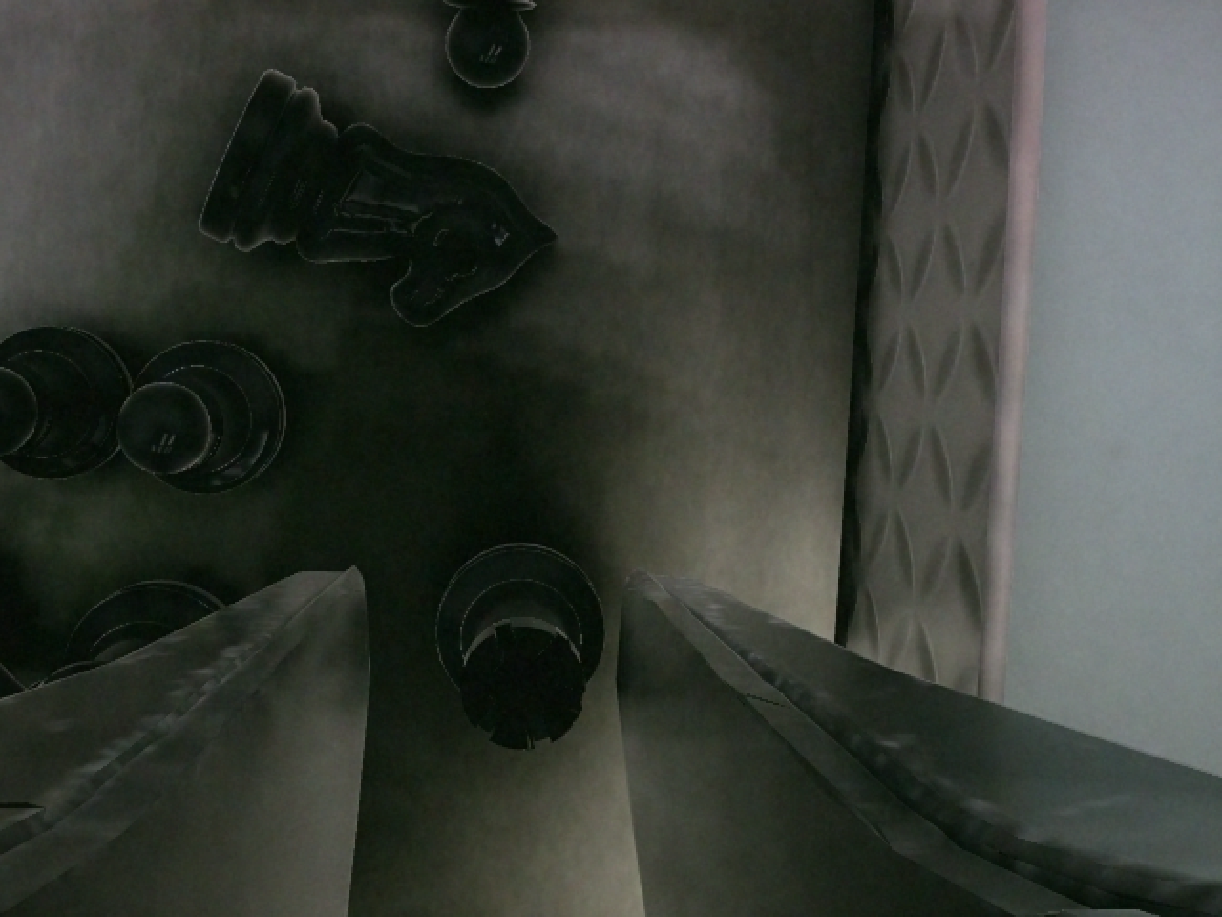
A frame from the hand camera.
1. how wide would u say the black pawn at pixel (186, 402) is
0.016 metres
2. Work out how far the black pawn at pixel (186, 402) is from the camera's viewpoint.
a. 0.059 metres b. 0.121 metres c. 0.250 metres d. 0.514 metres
b. 0.121 metres
